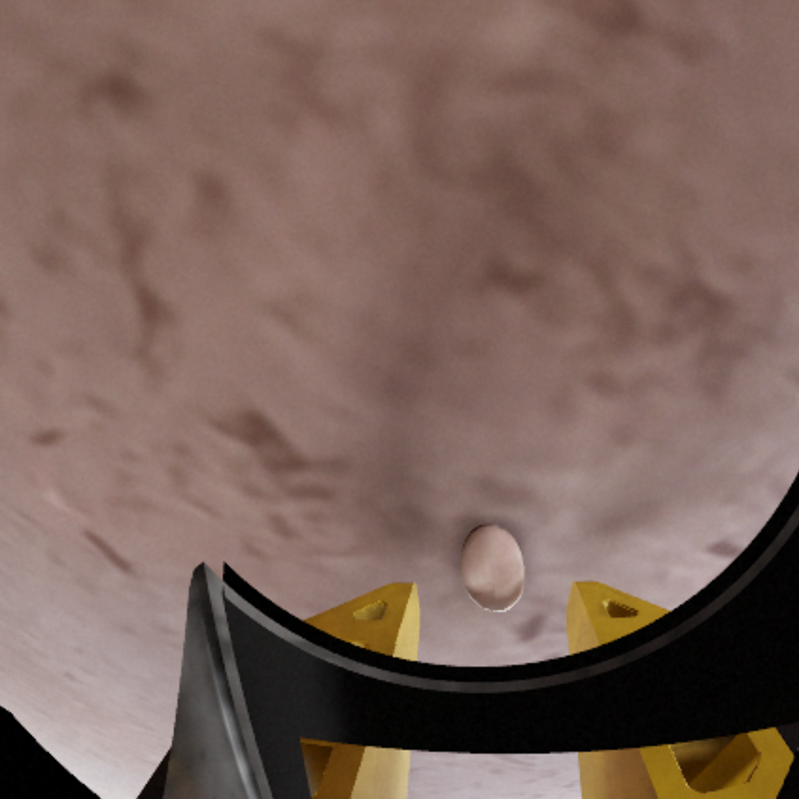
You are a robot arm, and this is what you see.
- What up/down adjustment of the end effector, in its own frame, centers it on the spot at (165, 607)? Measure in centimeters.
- Down by 2.9 centimeters
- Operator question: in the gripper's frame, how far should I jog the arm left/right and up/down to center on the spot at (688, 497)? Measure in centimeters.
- Right by 4.0 centimeters and up by 1.6 centimeters
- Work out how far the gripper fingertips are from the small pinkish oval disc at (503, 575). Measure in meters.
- 0.007 meters
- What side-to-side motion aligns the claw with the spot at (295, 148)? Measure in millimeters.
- Left by 29 millimeters
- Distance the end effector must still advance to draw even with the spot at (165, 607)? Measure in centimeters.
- 0.9 centimeters
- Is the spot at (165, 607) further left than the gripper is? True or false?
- True
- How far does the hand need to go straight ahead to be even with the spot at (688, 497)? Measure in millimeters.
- 12 millimeters
